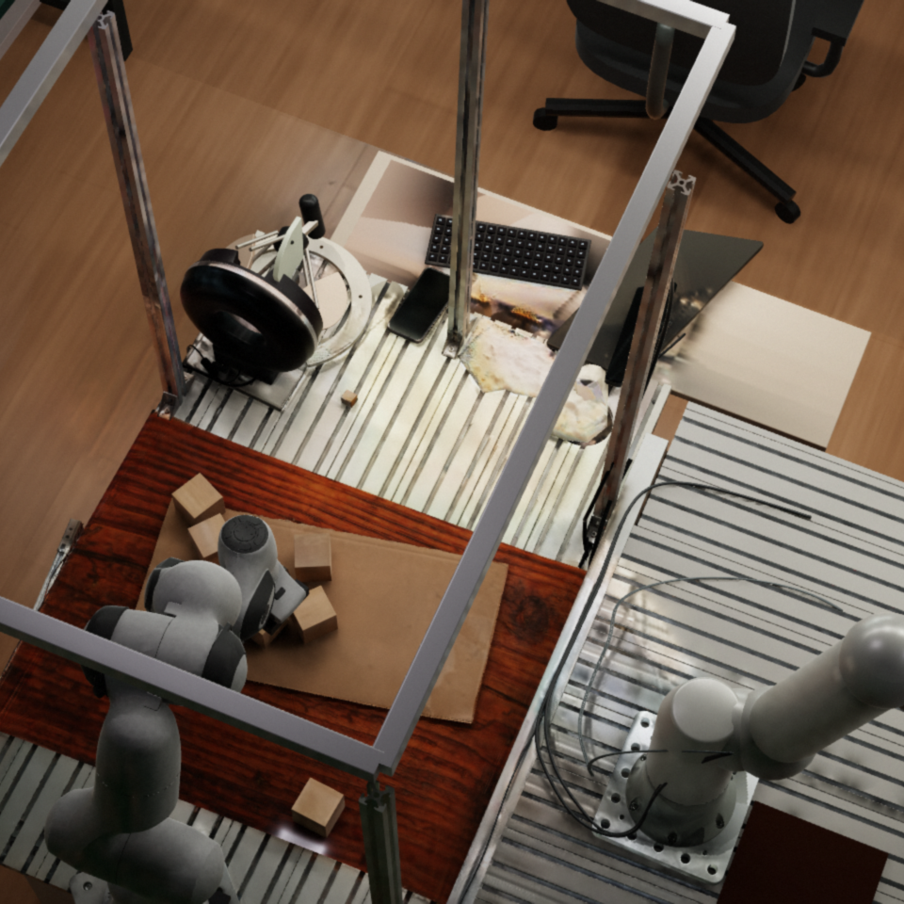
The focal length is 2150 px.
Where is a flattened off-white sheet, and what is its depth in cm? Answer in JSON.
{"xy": [512, 357], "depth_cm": 378.4}
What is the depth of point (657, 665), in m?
3.477
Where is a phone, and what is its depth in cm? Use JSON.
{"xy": [422, 300], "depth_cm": 381.9}
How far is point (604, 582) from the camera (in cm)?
352.3
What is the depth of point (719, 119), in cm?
442.4
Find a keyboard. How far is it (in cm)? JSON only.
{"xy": [550, 257], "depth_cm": 388.2}
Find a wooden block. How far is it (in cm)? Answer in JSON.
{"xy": [321, 614], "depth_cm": 347.1}
